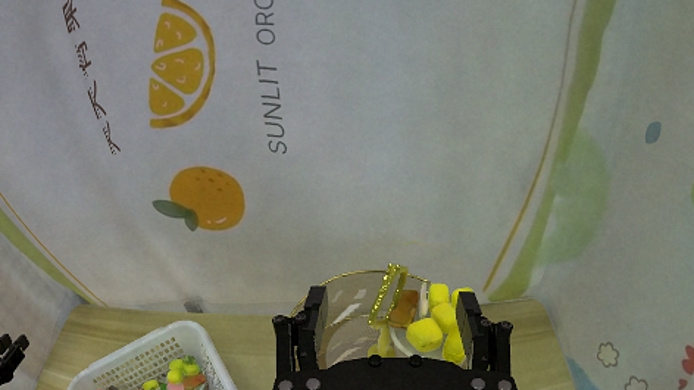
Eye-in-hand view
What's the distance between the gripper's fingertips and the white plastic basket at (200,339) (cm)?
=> 36.7 centimetres
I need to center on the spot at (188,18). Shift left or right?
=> left
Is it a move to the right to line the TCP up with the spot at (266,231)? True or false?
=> false
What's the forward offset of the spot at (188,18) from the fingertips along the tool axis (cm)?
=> 13.9 centimetres
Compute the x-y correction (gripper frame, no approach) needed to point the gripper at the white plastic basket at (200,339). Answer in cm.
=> left: 25.9 centimetres; down: 20.9 centimetres
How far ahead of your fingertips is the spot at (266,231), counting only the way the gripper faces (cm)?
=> 22.3 centimetres
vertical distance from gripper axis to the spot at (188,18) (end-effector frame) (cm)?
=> up: 17.8 centimetres
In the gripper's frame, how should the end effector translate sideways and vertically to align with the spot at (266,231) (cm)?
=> left: 15.2 centimetres; down: 7.4 centimetres
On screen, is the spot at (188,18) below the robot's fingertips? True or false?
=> false
